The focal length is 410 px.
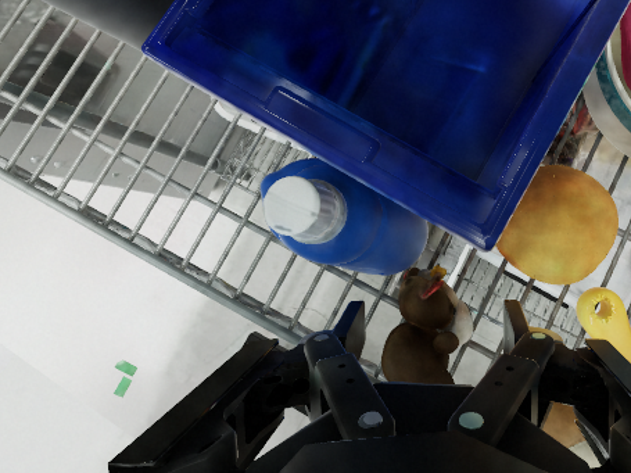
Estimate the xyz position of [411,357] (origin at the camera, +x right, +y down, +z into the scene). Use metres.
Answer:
(0.053, 0.060, 0.212)

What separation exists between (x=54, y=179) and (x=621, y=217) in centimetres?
130.9

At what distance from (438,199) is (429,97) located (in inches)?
5.97

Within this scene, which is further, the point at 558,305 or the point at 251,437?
the point at 558,305

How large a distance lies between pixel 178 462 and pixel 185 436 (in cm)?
1.1

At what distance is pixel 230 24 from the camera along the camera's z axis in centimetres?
16.5

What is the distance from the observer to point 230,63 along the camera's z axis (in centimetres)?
14.8

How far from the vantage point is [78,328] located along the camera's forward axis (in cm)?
123.9

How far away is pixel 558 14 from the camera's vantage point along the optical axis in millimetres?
219

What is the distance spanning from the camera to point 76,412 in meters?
1.23

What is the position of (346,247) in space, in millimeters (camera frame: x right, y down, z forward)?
(16, 3, 167)

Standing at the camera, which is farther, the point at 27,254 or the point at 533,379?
the point at 27,254

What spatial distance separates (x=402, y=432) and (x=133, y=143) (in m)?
0.75

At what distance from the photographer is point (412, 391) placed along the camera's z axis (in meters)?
0.13

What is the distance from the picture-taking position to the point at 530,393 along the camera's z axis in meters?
0.12

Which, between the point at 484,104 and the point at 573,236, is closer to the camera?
the point at 573,236

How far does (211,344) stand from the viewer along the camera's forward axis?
1.13 metres
